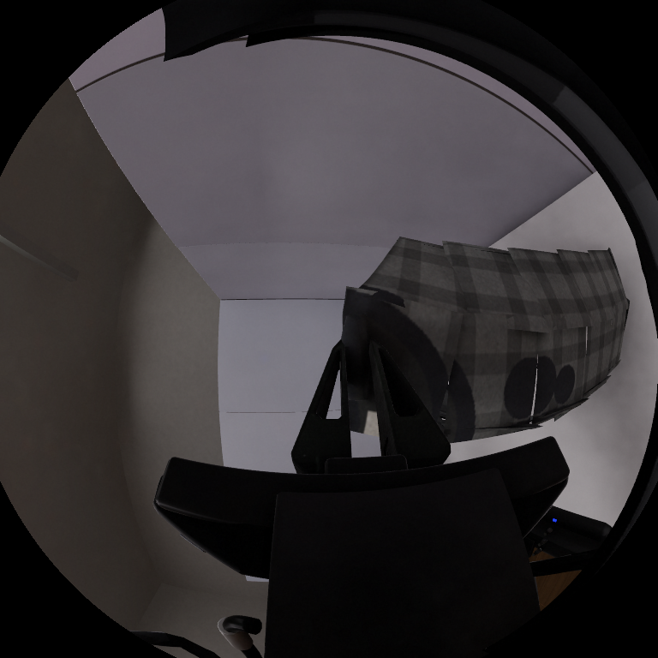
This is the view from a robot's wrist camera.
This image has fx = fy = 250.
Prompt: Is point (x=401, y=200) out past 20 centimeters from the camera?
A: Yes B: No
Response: A

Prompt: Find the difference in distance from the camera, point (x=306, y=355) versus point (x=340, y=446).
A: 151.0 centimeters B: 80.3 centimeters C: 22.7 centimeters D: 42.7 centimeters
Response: B

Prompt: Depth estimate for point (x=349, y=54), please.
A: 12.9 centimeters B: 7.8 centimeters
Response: A

